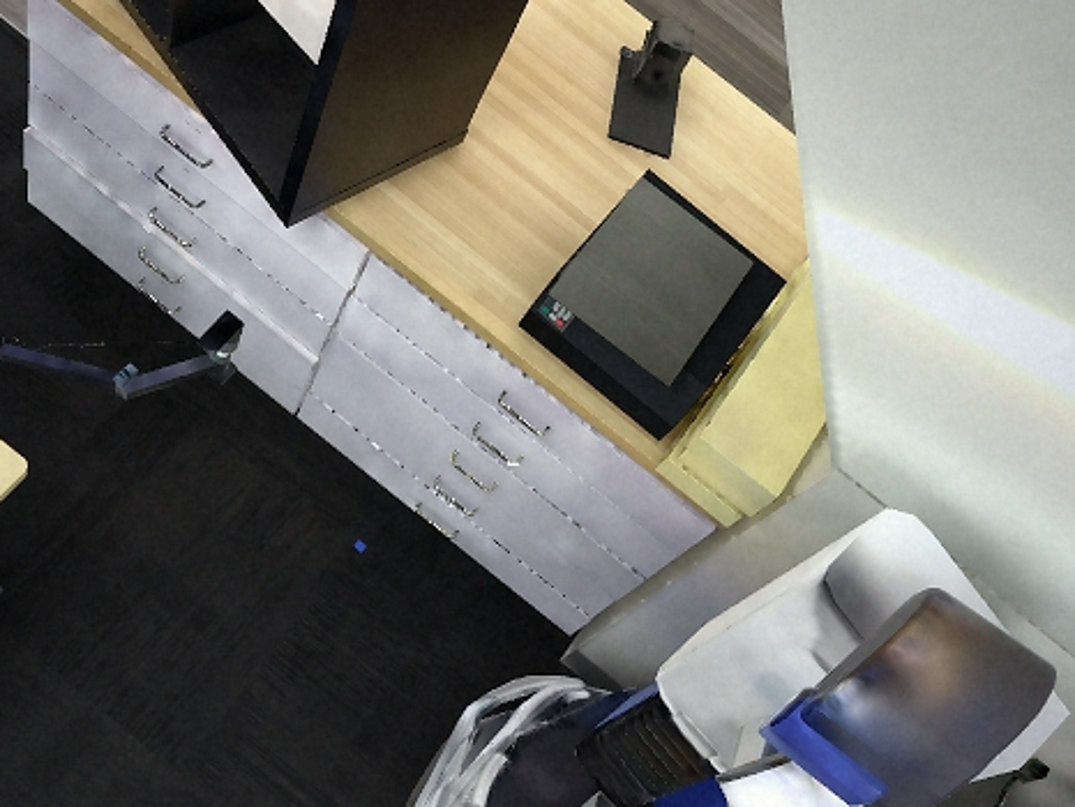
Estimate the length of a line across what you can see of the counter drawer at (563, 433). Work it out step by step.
Physical span ≈ 76.3 cm
Endpoints: (362, 273), (697, 541)
Span in the image = √((697 − 362)² + (541 − 273)²) = 429 px
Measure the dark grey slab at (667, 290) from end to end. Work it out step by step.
Physical span ≈ 24.5 cm
Endpoints: (594, 235), (711, 324)
Span in the image = √((711 − 594)² + (324 − 235)²) = 147 px
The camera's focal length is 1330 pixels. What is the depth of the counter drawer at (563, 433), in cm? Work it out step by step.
Distance = focal length × physical span ÷ span in the image = 1330 × 76.3 ÷ 429 = 236.5 cm
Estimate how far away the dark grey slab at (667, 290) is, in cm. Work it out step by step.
Distance = focal length × physical span ÷ span in the image = 1330 × 24.5 ÷ 147 = 221.7 cm
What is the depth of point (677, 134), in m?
2.608
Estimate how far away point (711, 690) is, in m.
2.061
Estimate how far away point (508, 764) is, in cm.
249.9
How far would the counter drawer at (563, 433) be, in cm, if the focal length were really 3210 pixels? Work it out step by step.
Distance = focal length × physical span ÷ span in the image = 3210 × 76.3 ÷ 429 = 570.9 cm
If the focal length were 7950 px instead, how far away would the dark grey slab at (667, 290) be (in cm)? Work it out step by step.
Distance = focal length × physical span ÷ span in the image = 7950 × 24.5 ÷ 147 = 1325.0 cm
